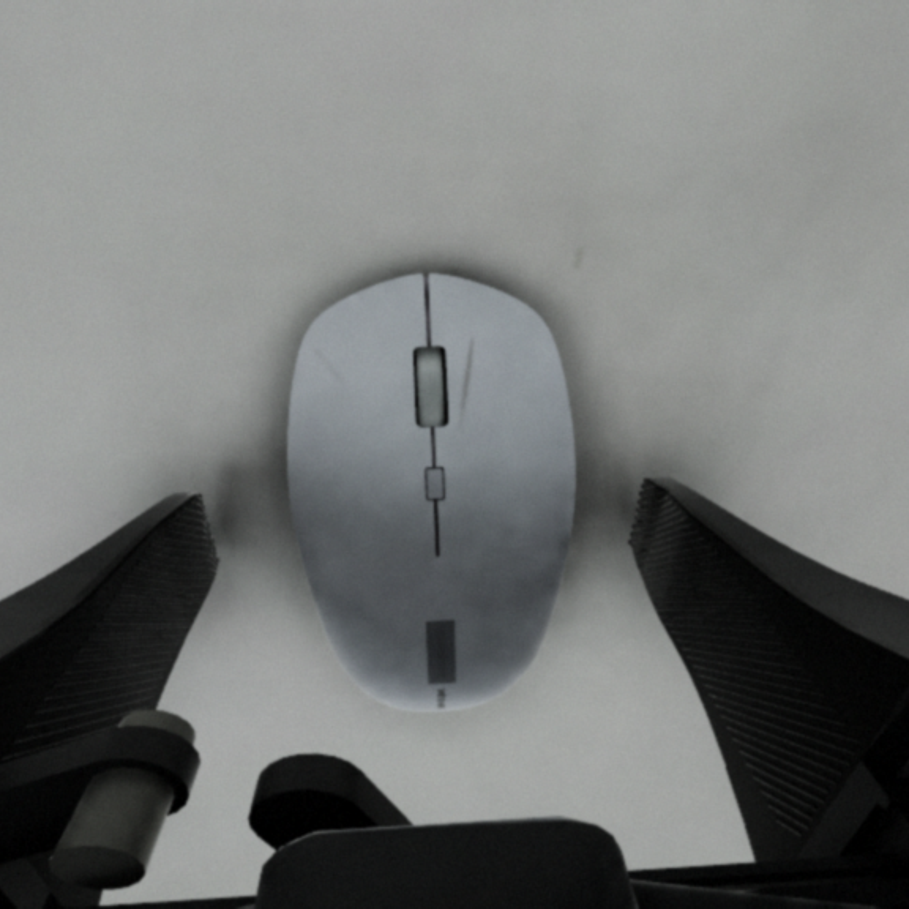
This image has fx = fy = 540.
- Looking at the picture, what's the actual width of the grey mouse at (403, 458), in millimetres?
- around 58 mm
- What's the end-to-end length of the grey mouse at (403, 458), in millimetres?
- around 92 mm
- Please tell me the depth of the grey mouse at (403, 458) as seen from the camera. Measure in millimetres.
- around 103 mm
